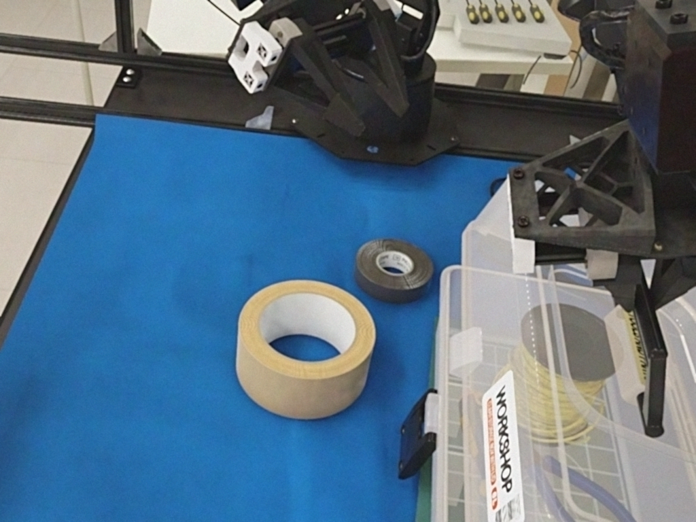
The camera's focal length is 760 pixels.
Need depth of the point at (312, 302) from the camera.
a) 65.4 centimetres
b) 134.0 centimetres
c) 15.5 centimetres
d) 31.9 centimetres
a)
Find the depth of the point at (289, 151).
a) 88.9 centimetres
b) 56.8 centimetres
a)
The electrical tape roll at (387, 284) is how far from the point at (355, 521)?
a) 23.8 centimetres
b) 37.7 centimetres
c) 15.1 centimetres
a)
